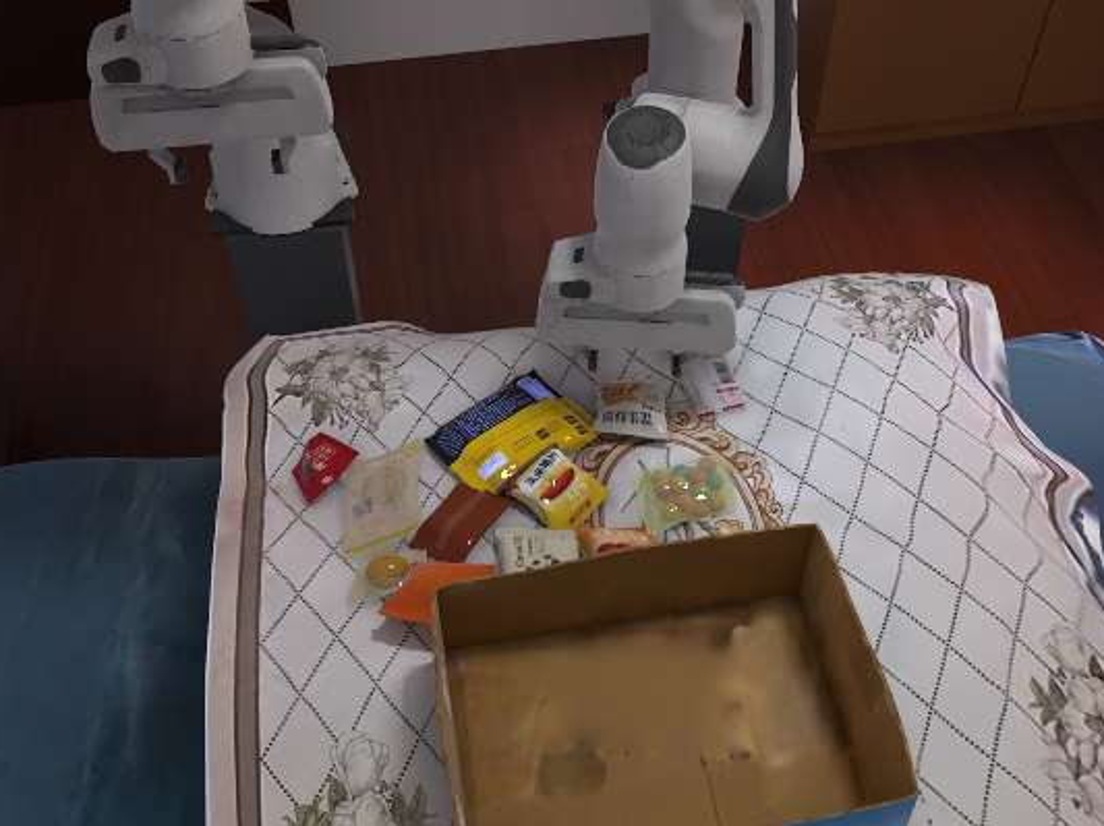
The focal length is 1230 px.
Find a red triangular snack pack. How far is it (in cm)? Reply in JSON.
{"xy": [315, 468], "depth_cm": 123.6}
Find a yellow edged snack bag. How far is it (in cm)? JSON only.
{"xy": [398, 470], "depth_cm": 121.0}
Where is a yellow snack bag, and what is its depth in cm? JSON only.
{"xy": [537, 477], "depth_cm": 121.2}
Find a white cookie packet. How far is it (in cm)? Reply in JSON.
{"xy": [638, 408], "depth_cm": 128.9}
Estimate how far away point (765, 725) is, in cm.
105.0
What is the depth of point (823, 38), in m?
2.71
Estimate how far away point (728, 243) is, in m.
1.64
